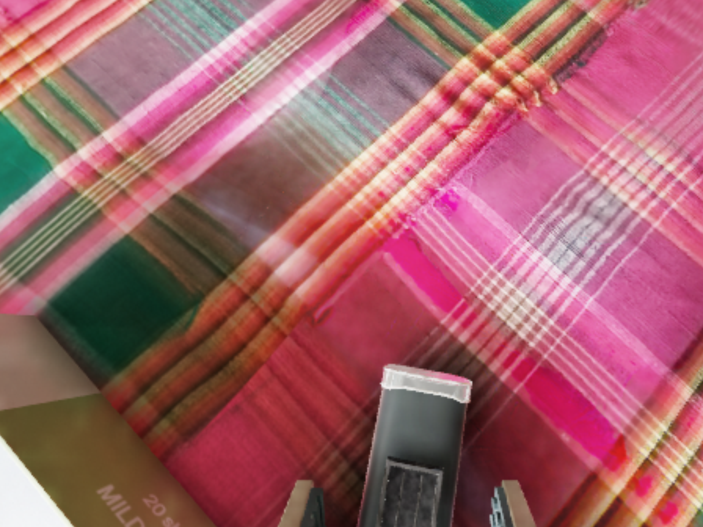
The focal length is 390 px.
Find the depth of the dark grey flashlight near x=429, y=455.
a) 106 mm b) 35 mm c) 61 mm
a) 106 mm
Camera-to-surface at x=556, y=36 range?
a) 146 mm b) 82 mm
a) 146 mm
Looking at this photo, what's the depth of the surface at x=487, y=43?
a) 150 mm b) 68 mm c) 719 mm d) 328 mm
a) 150 mm
